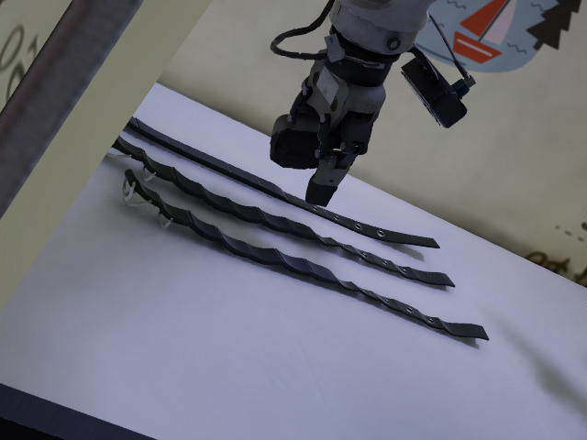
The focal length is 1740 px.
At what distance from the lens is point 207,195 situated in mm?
1521

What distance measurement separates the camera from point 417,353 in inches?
60.75

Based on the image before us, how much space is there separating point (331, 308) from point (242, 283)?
0.342 feet

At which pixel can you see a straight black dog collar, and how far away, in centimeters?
(398,238), 172.3 centimeters

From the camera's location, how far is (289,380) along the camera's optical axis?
134.7 cm

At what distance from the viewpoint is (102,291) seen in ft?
4.207

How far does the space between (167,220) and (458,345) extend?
32.5 centimetres

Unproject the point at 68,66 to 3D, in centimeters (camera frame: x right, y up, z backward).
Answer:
(-8.2, 5.6, -63.5)

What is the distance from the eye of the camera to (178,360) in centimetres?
126.6

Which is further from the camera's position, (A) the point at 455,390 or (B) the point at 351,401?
(A) the point at 455,390

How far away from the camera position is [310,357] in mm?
1403

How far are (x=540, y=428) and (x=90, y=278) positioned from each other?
49.0 cm

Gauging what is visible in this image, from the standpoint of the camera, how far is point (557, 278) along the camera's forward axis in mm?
1957

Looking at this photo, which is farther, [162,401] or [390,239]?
[390,239]

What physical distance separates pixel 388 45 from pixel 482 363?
345mm

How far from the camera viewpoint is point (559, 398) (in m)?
1.659

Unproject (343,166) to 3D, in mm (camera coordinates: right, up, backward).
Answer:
(43, 46, -1504)

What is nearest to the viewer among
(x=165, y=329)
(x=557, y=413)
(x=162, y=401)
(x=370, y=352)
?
(x=162, y=401)
